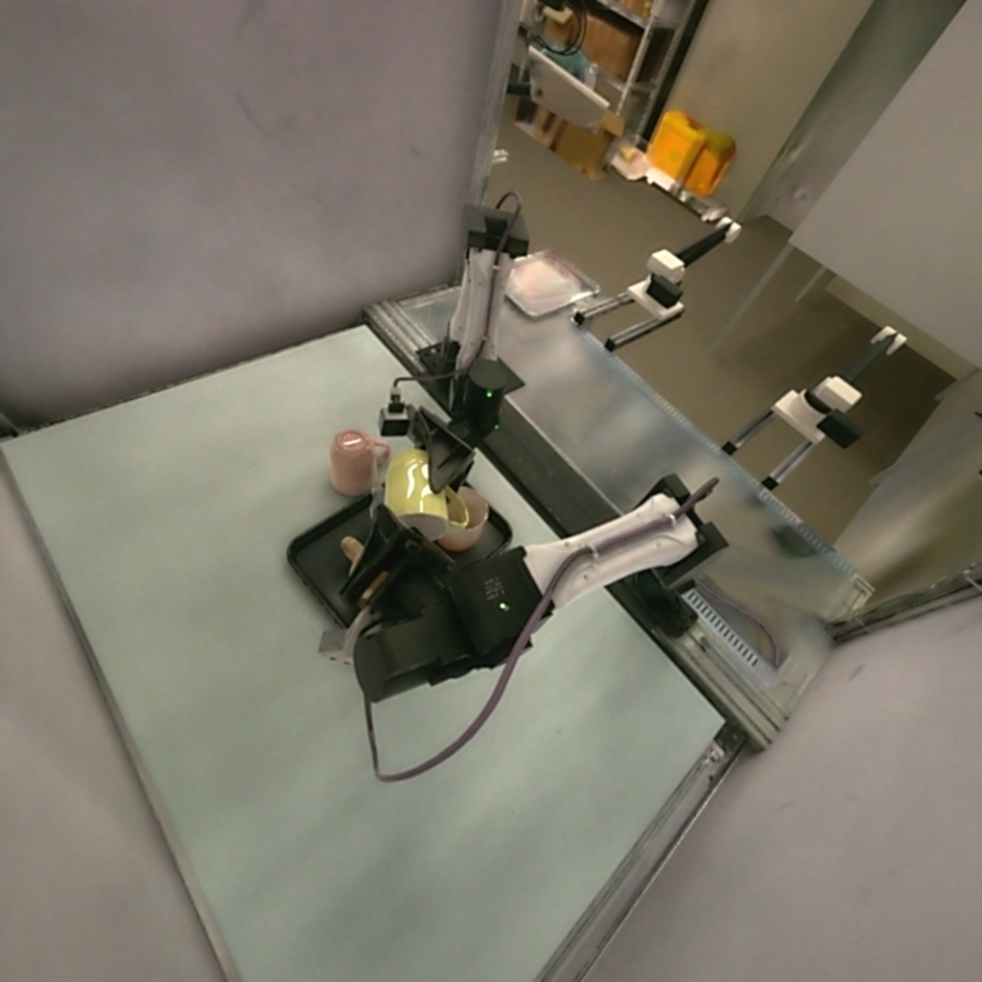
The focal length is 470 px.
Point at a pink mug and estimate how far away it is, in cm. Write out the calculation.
Position in the image: (350, 455)
Endpoints: (329, 452), (376, 473)
Apparent span = √((376 − 329)² + (473 − 452)²) = 51 px
True span ≈ 9.2 cm
Depth = focal length × true span ÷ apparent span = 470 × 9.2 ÷ 51 = 84.8 cm
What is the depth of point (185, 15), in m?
0.609
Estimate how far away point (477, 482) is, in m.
0.947
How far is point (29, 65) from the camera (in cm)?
55.6
